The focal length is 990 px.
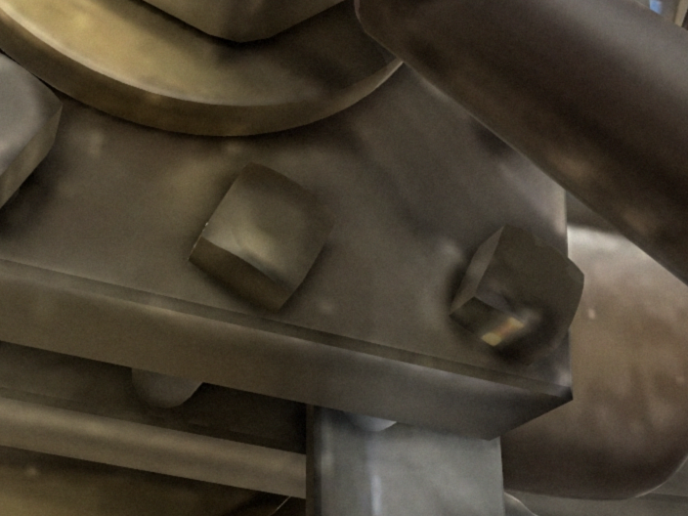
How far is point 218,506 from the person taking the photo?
0.154m

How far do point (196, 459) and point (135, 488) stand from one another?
45mm

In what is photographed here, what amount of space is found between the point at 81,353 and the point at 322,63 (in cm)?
3.0

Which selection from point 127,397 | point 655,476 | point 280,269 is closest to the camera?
point 280,269

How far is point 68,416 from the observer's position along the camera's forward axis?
99 millimetres

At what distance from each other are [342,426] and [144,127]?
0.134 feet

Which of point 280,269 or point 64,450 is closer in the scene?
point 280,269

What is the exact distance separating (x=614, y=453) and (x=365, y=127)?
88 millimetres

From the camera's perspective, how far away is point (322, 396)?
0.085m

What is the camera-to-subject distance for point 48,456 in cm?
14.8

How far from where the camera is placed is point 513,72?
0.061 meters

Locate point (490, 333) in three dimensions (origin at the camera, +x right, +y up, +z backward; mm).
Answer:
(11, -6, -78)

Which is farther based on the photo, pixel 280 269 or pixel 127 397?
pixel 127 397

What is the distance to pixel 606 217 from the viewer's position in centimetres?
6.2

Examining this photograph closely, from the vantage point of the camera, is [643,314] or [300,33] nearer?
[300,33]

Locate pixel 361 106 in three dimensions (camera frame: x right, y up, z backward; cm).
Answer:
(0.1, 1.3, -8.5)

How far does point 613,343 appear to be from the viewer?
157 mm

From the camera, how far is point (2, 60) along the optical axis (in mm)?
63

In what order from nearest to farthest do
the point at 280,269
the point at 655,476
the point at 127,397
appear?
the point at 280,269 → the point at 127,397 → the point at 655,476

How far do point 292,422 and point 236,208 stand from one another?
0.133 ft

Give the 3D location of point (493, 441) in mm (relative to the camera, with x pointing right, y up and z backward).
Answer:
(16, -20, -108)

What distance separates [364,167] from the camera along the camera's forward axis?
82mm

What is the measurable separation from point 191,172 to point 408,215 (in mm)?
18
